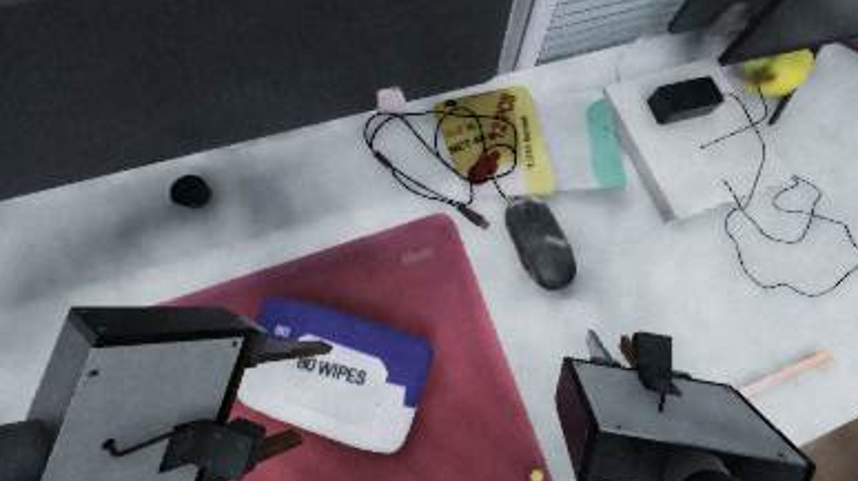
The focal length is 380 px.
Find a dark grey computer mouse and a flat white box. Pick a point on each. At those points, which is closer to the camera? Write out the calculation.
Dark grey computer mouse: at (537, 253), depth ≈ 47.3 cm
Flat white box: at (670, 147), depth ≈ 54.2 cm
Compare the depths: 47.3 < 54.2
Answer: dark grey computer mouse
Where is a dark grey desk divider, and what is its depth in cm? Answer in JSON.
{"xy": [220, 23], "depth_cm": 35.0}
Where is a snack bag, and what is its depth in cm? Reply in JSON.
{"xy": [522, 116], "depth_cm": 55.0}
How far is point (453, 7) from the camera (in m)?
0.42
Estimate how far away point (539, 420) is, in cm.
44.0
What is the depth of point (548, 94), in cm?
59.6
